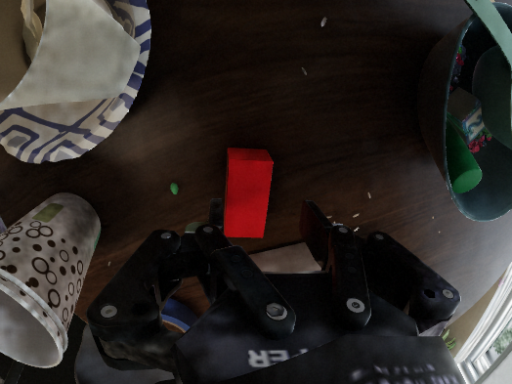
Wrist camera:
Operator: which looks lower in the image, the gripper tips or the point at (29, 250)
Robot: the point at (29, 250)
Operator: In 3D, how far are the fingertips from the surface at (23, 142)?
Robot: roughly 0.174 m
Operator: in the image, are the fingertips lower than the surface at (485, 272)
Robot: no
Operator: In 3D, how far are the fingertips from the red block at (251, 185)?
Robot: roughly 0.020 m
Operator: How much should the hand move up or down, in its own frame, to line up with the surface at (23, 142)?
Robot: 0.051 m up
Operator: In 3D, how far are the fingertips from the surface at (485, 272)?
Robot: roughly 0.416 m
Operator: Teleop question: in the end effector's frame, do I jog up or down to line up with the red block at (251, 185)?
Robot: up
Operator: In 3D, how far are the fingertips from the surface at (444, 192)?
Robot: roughly 0.208 m
